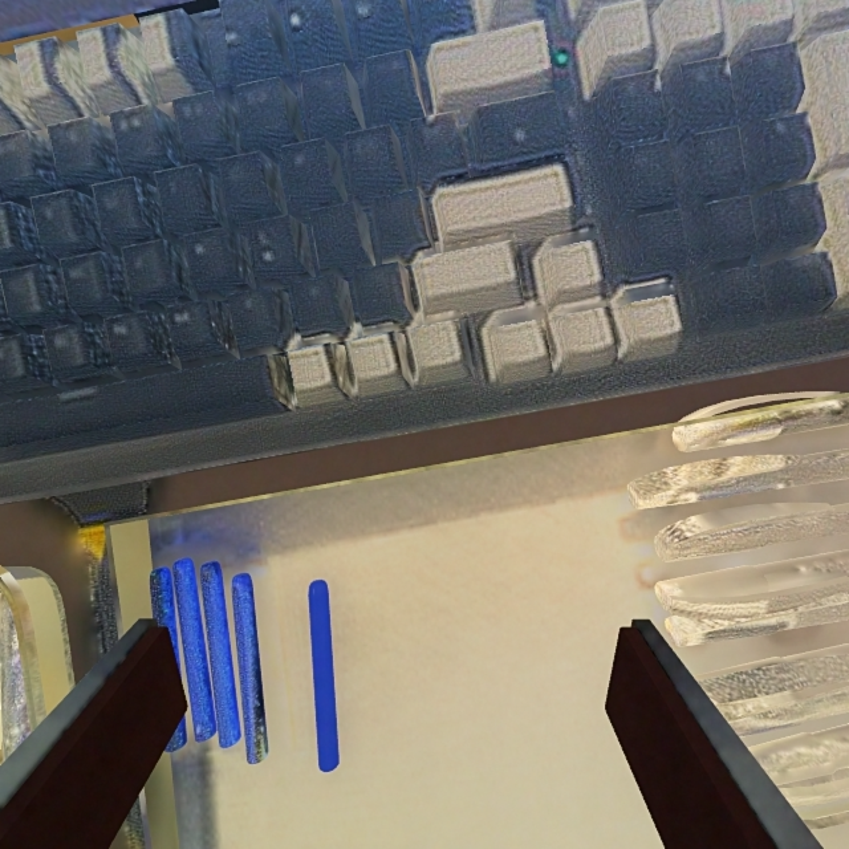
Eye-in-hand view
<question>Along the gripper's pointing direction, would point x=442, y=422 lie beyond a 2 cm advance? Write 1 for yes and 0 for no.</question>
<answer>1</answer>
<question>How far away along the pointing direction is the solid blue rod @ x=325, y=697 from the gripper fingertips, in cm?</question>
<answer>Close to 2.7 cm.</answer>
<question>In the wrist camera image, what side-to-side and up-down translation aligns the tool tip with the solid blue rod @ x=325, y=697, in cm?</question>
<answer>2.4 cm left and 4.3 cm down, roughly.</answer>
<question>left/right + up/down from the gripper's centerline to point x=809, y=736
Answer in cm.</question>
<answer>Shift it 11.5 cm right and 4.4 cm down.</answer>
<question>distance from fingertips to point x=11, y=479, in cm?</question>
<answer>That's about 14.0 cm.</answer>
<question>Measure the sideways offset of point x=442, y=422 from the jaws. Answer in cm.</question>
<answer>I'd say 1.2 cm right.</answer>
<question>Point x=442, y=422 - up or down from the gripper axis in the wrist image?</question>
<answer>Move the hand up.</answer>
